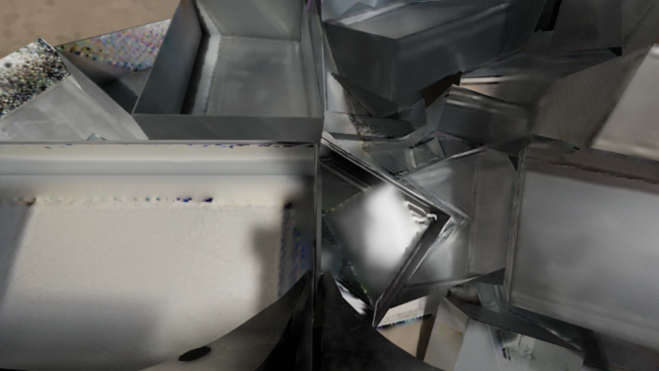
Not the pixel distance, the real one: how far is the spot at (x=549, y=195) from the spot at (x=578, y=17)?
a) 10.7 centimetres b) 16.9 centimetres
b) 16.9 centimetres
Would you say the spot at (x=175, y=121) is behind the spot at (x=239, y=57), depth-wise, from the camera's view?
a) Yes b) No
b) No
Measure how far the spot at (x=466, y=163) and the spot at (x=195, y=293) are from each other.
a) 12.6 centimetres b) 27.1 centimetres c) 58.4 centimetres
b) 27.1 centimetres
